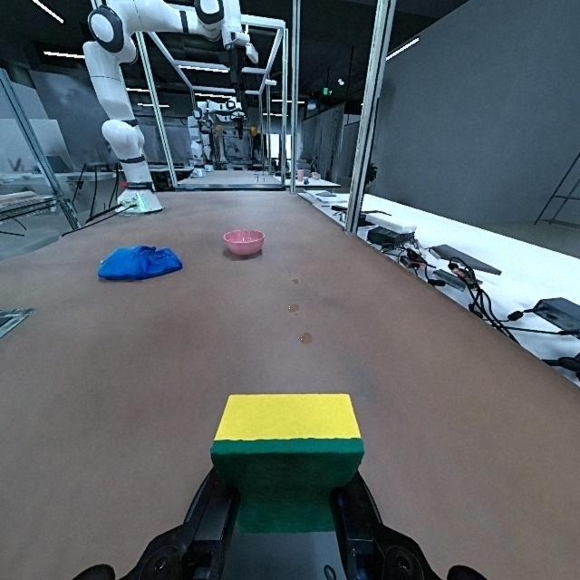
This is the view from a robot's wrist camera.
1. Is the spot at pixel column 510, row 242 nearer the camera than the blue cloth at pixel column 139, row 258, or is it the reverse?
the blue cloth at pixel column 139, row 258
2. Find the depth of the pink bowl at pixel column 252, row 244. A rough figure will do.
66 cm
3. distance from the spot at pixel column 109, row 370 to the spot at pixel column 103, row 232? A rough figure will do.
81 cm
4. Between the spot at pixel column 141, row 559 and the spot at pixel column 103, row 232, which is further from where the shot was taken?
the spot at pixel column 103, row 232
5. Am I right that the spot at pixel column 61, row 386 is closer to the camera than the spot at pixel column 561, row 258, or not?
yep
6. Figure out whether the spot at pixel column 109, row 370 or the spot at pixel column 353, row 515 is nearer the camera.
the spot at pixel column 353, row 515
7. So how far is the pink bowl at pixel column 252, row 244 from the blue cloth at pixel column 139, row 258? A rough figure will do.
31 cm
